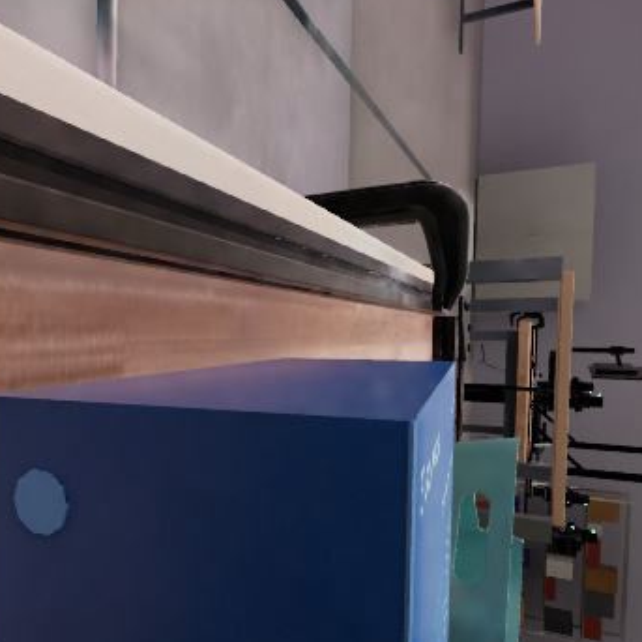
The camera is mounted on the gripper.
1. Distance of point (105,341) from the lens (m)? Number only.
0.142
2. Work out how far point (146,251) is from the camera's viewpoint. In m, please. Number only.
0.128
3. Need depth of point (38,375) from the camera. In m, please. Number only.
0.120
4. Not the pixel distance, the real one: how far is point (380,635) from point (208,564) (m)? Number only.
0.022
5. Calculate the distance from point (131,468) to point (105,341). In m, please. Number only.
0.071
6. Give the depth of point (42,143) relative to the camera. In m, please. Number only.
0.097
